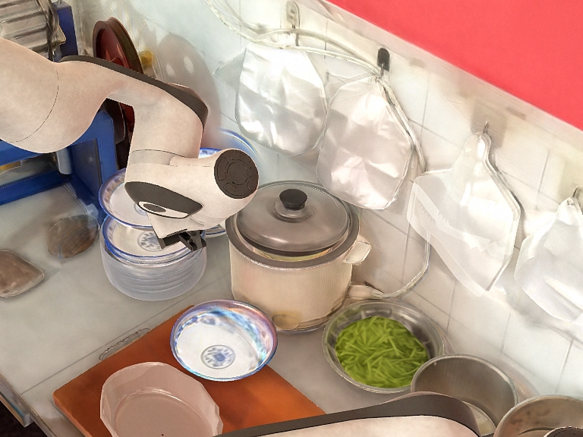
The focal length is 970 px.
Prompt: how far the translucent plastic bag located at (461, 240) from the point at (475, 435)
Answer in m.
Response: 0.68

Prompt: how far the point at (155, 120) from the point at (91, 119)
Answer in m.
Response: 0.16

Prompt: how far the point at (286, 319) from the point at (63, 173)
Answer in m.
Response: 0.63

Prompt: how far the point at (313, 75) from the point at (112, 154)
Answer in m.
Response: 0.41

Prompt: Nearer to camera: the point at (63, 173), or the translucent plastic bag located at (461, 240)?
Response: translucent plastic bag located at (461, 240)

